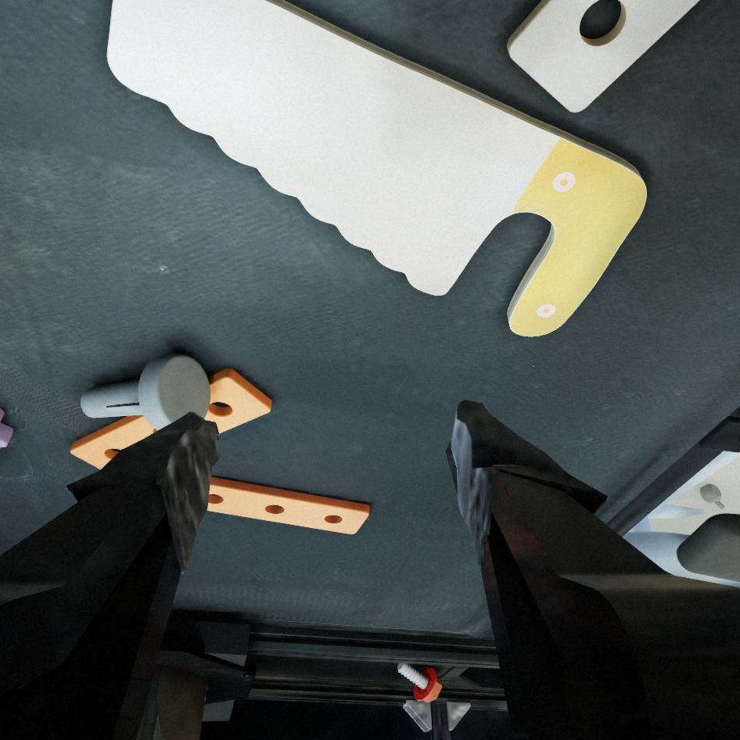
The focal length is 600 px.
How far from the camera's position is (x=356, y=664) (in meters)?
0.63

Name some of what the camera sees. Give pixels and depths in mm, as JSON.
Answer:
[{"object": "off-white strip", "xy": [569, 59], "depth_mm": 161}, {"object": "bolt", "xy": [424, 690], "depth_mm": 622}, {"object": "orange strip", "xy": [303, 514], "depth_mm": 358}, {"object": "saw", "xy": [302, 111], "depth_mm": 171}, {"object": "grey fastener", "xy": [185, 382], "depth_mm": 250}]

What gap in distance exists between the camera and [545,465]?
10.5 centimetres

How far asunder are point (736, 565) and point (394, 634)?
1.032ft

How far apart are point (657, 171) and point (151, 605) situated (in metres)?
0.19

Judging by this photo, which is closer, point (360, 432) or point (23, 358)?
point (23, 358)

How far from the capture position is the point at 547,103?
0.576 ft

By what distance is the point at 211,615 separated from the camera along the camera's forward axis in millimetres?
512

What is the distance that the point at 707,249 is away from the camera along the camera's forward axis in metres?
0.22

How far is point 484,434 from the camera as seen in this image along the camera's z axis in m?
0.12

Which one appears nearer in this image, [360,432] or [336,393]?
[336,393]

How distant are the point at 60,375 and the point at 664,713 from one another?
0.27m

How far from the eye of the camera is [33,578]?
80 mm

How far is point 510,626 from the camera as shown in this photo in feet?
0.33

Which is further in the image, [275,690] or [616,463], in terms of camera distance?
[275,690]

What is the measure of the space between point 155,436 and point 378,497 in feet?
0.83

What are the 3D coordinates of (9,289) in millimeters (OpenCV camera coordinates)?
(-138, -31, 230)

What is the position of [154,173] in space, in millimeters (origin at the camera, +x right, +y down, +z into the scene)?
(-69, -63, 192)
